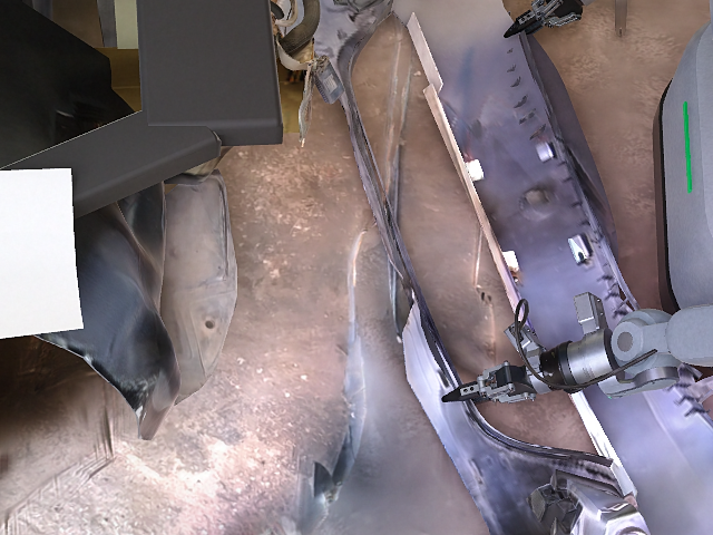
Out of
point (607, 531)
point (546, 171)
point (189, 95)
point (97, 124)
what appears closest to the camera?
point (189, 95)

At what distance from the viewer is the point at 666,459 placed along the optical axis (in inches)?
84.30

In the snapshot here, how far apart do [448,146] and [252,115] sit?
920 millimetres

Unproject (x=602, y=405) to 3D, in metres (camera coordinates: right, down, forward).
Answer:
(0.352, 0.197, 2.194)

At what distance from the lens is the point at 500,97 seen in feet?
8.027

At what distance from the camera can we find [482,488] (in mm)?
2090

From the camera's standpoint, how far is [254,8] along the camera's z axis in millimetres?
1579

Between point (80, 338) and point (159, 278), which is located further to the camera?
point (159, 278)

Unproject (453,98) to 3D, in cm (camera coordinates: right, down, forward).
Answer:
(15.6, -27.0, 244.8)

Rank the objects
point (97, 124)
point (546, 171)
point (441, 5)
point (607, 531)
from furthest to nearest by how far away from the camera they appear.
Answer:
point (441, 5) → point (546, 171) → point (607, 531) → point (97, 124)

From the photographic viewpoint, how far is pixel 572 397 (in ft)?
7.197

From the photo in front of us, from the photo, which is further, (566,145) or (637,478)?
(566,145)

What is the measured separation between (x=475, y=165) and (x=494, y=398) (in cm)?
40.2

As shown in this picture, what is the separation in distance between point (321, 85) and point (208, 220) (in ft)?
0.842

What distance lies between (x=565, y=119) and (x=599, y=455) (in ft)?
1.838

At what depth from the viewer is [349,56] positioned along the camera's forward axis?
96.53 inches

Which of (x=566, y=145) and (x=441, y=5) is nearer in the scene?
(x=566, y=145)

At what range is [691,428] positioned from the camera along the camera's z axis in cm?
214.9

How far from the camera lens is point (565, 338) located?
88.42 inches

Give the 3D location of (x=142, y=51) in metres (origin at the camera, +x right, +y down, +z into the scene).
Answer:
(-0.216, -0.217, 1.543)

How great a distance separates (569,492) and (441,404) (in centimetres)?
22.5

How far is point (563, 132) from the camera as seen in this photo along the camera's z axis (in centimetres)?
239.6

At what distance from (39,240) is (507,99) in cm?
118.0
